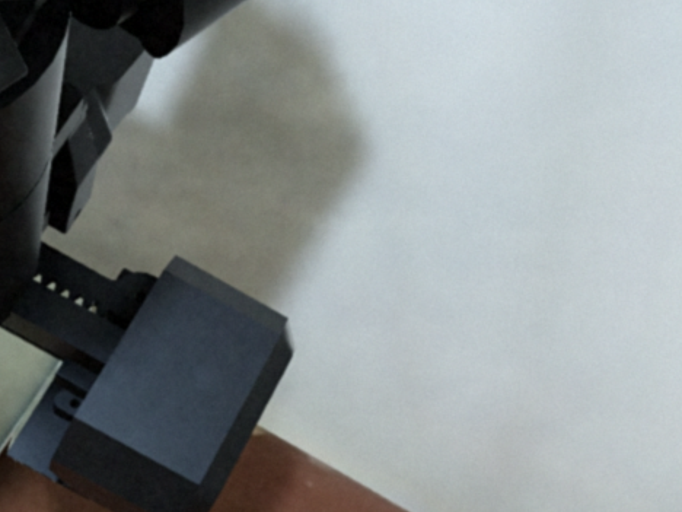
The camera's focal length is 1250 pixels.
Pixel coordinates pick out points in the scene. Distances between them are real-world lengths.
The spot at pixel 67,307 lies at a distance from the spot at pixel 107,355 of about 0.6 in.
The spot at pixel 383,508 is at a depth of 17.9 in.
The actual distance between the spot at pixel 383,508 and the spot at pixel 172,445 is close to 7.0 in.
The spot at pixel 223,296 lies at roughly 12.4 in from the camera.
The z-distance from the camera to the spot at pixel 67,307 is 12.0 in.
